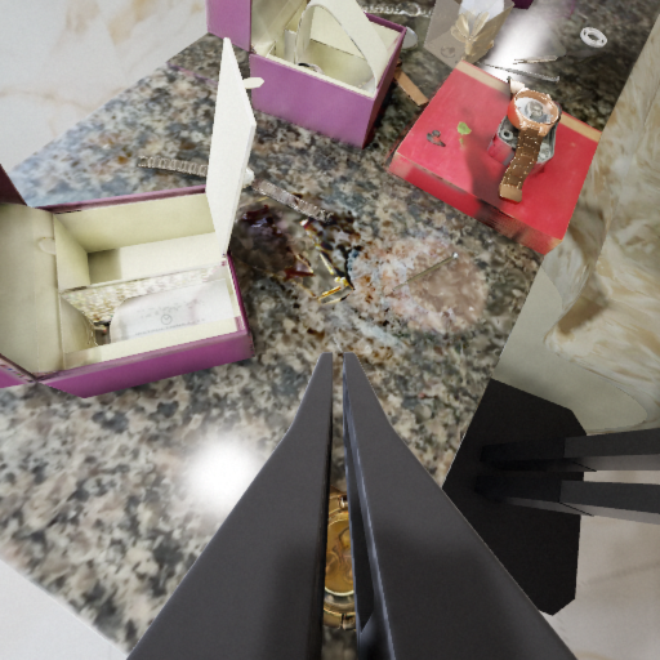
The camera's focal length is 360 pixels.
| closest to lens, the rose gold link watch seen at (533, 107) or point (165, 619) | point (165, 619) |
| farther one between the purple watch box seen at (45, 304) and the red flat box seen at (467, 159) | the red flat box |
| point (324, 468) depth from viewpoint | 6.1 cm |
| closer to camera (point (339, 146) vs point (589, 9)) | point (339, 146) |
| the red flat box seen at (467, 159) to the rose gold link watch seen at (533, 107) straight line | 6.6 cm |
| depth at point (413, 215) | 31.5 cm |
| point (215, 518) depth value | 21.2 cm |
